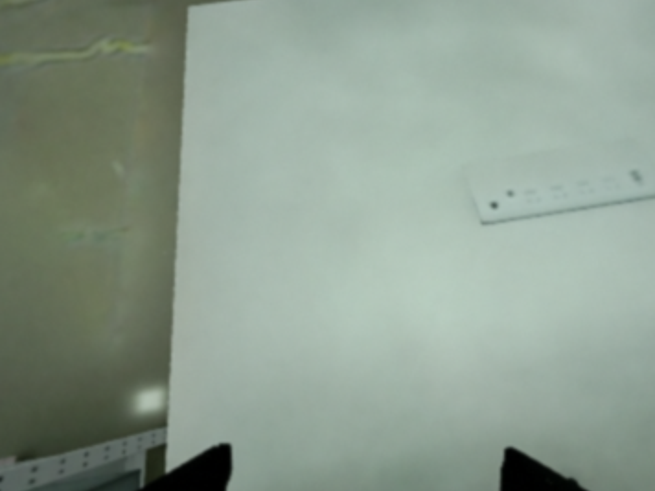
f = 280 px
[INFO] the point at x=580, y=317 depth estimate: 33 cm
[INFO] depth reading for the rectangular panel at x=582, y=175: 42 cm
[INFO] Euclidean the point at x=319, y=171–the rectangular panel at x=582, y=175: 42 cm
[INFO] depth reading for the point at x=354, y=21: 64 cm
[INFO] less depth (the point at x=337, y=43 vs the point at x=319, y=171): the point at x=319, y=171
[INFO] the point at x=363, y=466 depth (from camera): 29 cm
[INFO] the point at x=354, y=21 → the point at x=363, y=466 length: 79 cm
